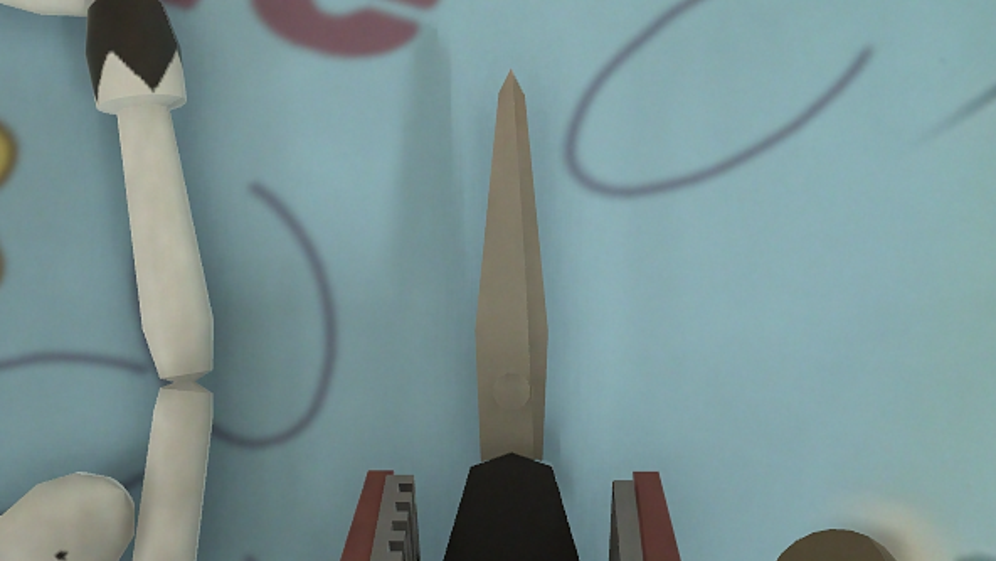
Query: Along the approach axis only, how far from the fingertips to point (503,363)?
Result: 12 millimetres
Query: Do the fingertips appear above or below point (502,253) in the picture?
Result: Below
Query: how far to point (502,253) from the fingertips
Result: 41 millimetres
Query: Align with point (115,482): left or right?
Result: Left
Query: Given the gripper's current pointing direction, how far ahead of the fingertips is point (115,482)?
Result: 13 millimetres
